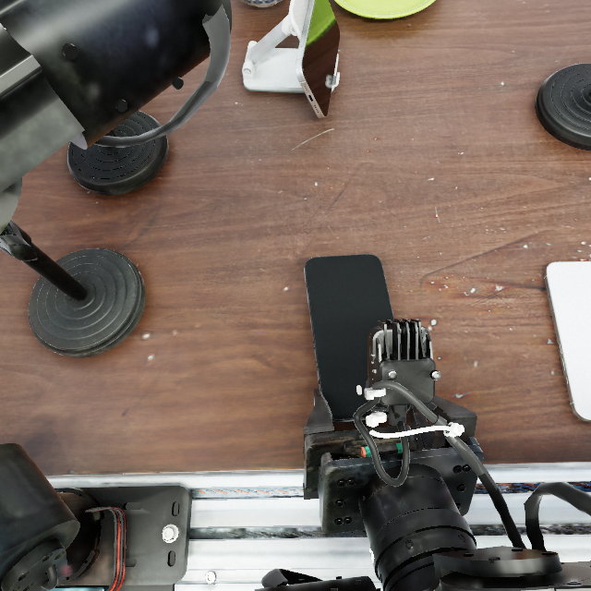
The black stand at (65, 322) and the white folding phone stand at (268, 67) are 373 millimetres apart.
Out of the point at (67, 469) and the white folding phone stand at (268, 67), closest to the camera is the point at (67, 469).
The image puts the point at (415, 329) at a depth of 278 millimetres.
